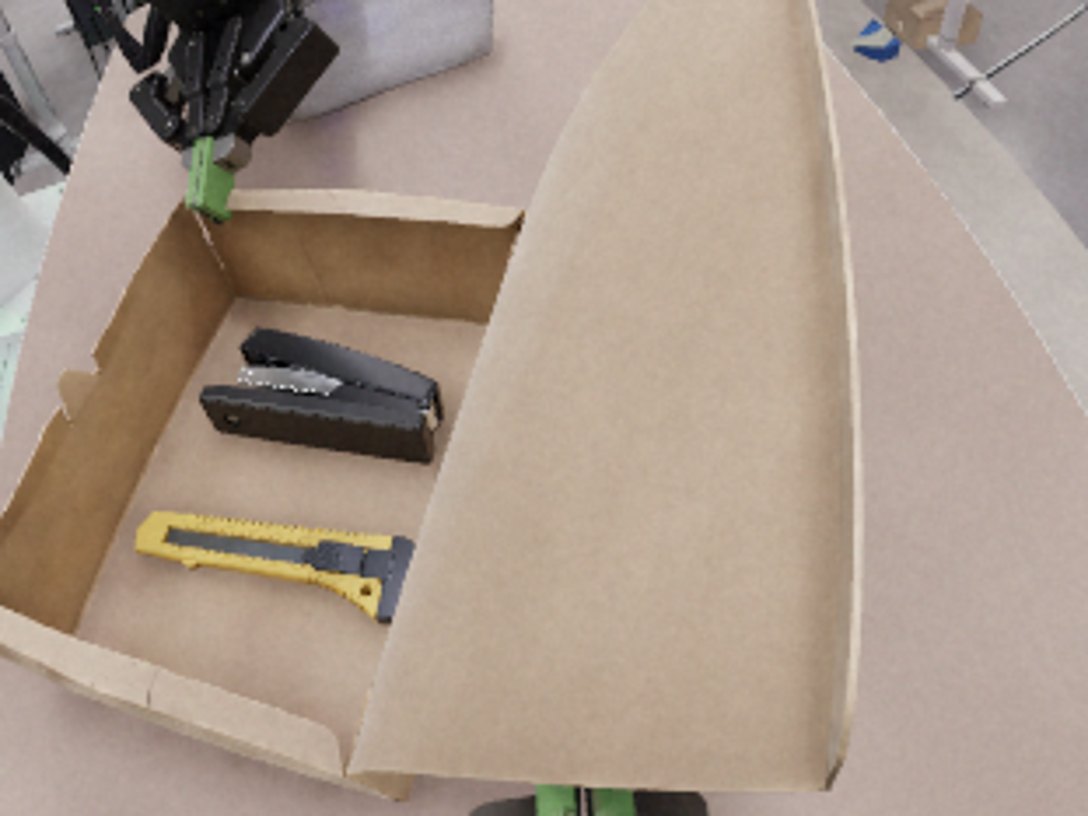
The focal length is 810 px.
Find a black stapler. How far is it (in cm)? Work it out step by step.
Position in the image: (327, 408)
Edge pixels: (314, 447), (332, 344)
Size in the image = √((332 − 314)² + (447 − 344)²) = 105 px
Physical size ≈ 5.1 cm
Depth = focal length × physical size / size in the image = 810 × 5.1 / 105 = 39.3 cm
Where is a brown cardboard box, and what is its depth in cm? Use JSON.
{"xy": [627, 299], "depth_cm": 17.0}
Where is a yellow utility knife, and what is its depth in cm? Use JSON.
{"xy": [355, 576], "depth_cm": 33.8}
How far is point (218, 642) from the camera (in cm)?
33.5
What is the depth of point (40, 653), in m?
0.247
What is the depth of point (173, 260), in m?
0.385
